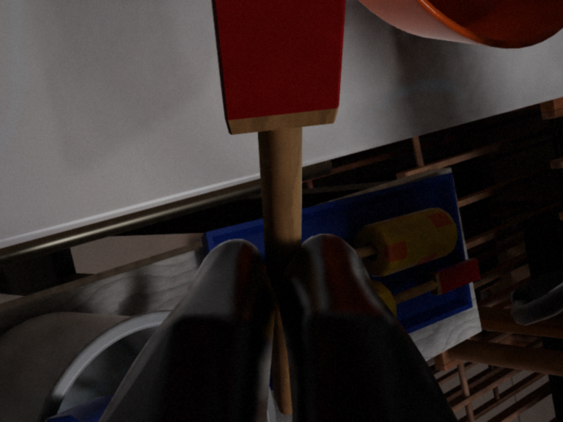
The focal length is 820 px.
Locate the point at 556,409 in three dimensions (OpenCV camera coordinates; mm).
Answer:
(336, 243, 994)

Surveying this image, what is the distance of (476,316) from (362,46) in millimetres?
229

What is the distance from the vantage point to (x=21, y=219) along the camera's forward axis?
235mm

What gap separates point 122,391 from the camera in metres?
0.083

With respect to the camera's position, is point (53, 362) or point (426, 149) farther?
point (426, 149)

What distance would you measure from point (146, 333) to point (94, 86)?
0.353 ft

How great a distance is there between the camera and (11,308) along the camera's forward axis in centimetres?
31.8

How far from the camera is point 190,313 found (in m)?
0.088

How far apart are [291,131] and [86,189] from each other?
0.170 meters

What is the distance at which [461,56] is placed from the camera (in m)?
0.360

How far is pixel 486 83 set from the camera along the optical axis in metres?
0.370

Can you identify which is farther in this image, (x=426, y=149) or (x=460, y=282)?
(x=426, y=149)

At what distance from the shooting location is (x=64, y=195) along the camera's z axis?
243mm

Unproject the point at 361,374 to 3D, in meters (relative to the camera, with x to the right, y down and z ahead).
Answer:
(0.008, 0.016, 0.079)

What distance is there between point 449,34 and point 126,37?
0.105 meters

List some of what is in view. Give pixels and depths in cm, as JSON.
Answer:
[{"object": "yellow cylinder", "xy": [430, 226], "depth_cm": 42.5}, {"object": "red block", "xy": [446, 278], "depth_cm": 44.7}]

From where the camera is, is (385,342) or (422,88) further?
(422,88)

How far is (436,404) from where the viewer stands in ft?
0.263
